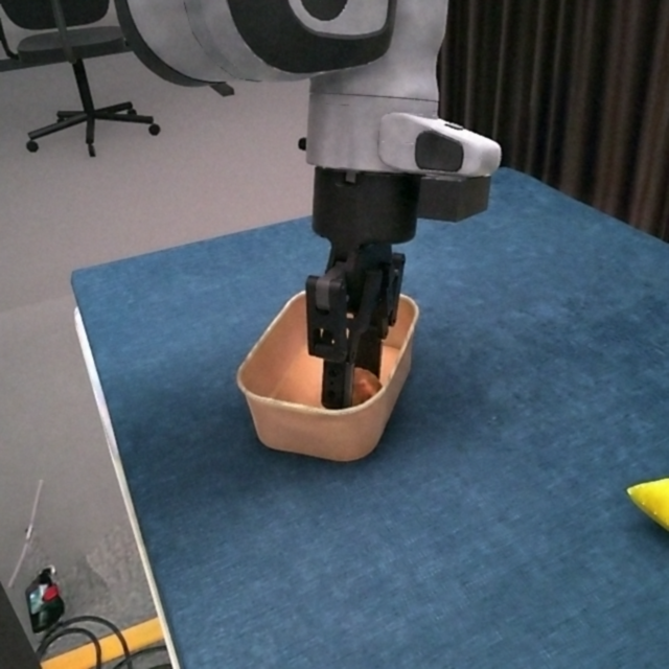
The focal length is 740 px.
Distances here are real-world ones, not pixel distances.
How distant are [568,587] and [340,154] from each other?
30.2 cm

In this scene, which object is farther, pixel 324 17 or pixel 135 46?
pixel 135 46

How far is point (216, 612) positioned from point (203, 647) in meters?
0.024

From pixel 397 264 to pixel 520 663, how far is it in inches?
11.83

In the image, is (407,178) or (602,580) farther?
(407,178)

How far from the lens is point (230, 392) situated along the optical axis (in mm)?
627

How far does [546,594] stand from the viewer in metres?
0.436

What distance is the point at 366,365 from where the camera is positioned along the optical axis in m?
0.582

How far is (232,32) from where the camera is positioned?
15.66 inches

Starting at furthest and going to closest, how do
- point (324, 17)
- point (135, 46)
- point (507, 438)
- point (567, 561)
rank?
point (507, 438)
point (135, 46)
point (567, 561)
point (324, 17)

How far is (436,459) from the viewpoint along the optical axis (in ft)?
1.771

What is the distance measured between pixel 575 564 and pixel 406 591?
106 mm

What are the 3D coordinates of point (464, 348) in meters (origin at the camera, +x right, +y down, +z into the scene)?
(0.116, 0.013, 0.657)

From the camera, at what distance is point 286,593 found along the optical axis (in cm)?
45.0

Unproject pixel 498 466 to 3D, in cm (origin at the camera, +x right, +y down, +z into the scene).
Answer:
(11.8, 9.5, 52.9)

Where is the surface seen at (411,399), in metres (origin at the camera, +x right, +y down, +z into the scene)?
(0.063, 0.053, 0.601)

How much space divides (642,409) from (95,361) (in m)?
0.478

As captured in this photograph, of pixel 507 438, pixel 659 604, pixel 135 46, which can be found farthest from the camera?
pixel 507 438

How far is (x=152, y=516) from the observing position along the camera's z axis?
1.679 ft

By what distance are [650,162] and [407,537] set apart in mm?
781

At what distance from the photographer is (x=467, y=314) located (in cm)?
70.5

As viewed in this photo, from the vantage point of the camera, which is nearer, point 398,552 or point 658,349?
point 398,552

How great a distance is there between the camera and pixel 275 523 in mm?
499
